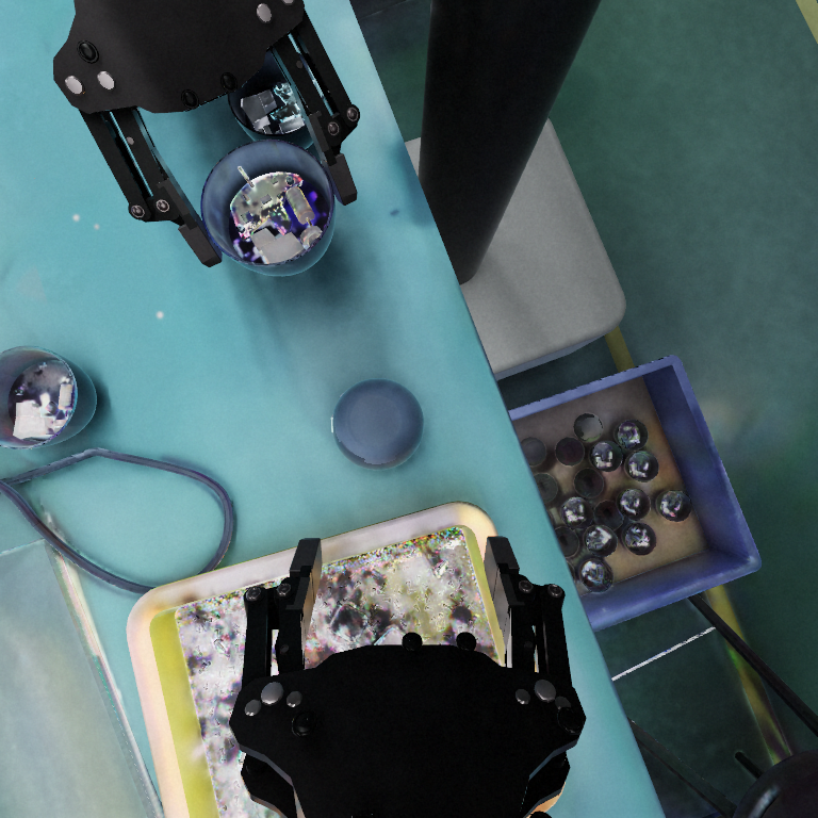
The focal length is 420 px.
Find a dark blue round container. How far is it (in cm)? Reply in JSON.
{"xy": [251, 185], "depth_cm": 20.9}
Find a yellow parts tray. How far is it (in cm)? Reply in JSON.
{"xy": [147, 651], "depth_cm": 24.2}
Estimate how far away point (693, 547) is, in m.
0.840
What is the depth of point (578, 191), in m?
0.797
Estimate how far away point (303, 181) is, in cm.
21.4
